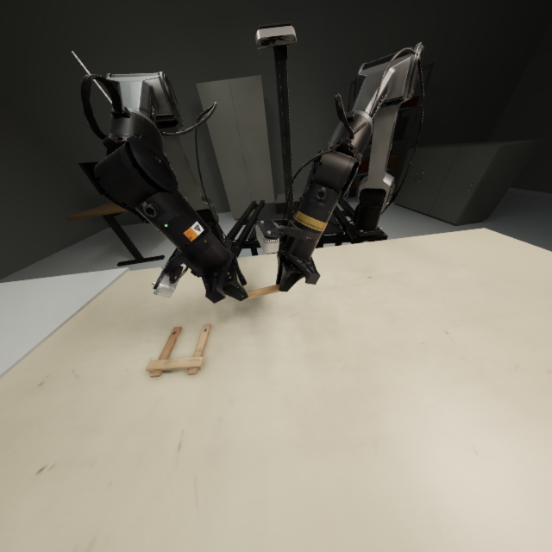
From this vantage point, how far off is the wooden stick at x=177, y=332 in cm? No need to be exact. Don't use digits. Thirty-eight centimetres.
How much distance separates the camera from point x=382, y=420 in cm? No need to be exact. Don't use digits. Twenty-three centimetres.
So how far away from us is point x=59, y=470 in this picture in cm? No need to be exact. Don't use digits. Twenty-three centimetres.
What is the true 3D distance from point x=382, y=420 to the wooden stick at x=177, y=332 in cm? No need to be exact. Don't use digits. Forty-two centimetres.
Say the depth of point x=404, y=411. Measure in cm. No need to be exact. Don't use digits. Twenty-three centimetres.
